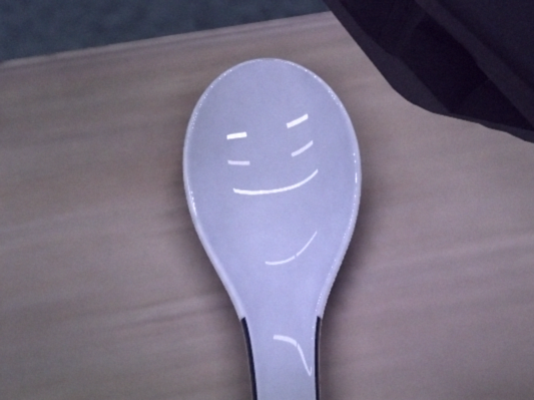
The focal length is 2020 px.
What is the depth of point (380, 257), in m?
0.470
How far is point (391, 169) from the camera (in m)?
0.486
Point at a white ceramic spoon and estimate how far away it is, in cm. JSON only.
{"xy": [285, 234], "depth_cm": 46.6}
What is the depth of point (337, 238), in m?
0.460
